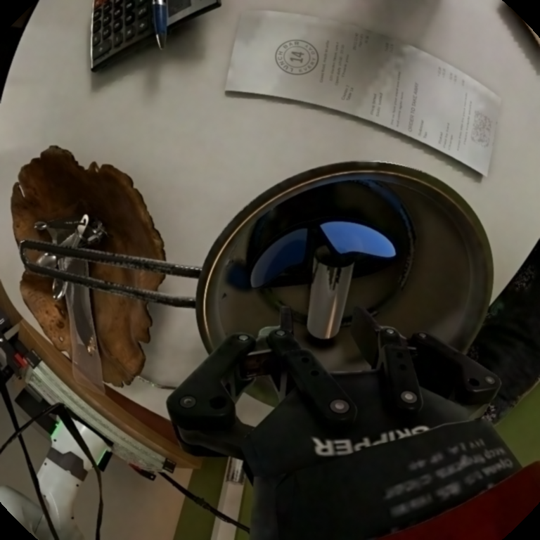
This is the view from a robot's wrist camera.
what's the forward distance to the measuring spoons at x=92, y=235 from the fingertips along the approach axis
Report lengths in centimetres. around 4.4 cm
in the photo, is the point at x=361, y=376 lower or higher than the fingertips lower
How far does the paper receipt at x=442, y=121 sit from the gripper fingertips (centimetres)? around 19.4 cm
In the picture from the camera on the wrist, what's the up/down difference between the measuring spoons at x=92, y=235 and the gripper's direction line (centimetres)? 5.7 cm up
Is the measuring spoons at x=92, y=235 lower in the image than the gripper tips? no
